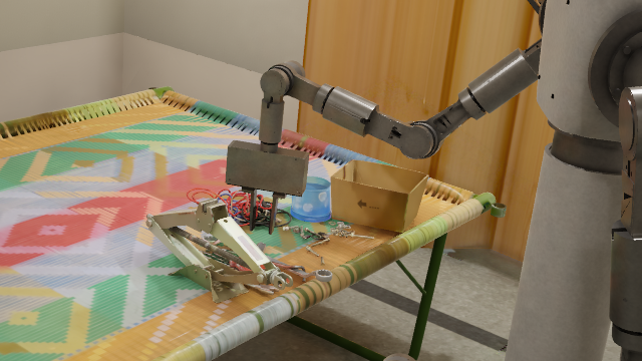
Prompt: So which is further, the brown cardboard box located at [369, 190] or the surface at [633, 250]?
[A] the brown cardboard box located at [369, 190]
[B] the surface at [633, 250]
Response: A

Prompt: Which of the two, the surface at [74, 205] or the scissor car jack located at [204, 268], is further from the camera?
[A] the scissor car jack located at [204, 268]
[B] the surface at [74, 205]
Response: B

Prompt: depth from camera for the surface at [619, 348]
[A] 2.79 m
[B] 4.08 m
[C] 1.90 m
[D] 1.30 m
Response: A

